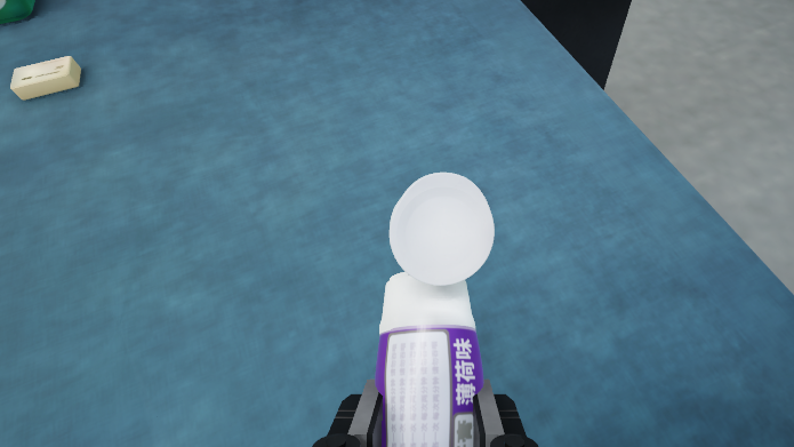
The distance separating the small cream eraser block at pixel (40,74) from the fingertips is 0.420 metres.
